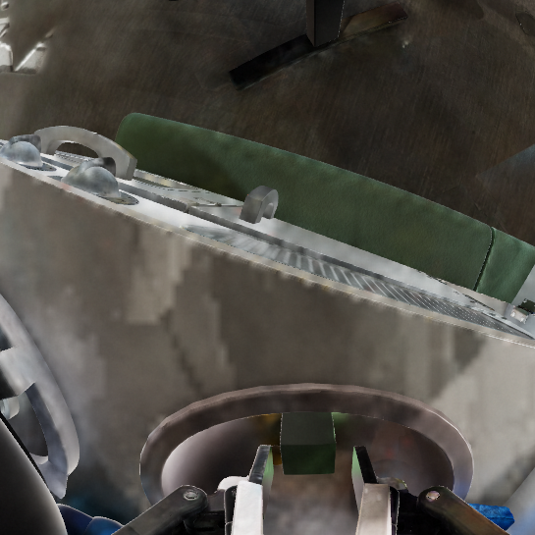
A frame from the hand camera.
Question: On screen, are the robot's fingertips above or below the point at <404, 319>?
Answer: below

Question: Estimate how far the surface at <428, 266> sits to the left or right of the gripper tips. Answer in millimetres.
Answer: right 204 millimetres

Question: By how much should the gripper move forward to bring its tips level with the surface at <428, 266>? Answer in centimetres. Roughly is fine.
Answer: 38 centimetres

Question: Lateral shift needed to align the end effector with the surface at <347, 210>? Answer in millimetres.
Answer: right 57 millimetres

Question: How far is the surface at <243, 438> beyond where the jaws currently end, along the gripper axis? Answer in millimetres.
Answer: 25 millimetres

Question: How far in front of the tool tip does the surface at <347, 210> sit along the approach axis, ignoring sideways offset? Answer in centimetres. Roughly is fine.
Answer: 36 centimetres

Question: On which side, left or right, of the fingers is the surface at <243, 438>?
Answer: left

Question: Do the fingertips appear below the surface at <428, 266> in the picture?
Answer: yes

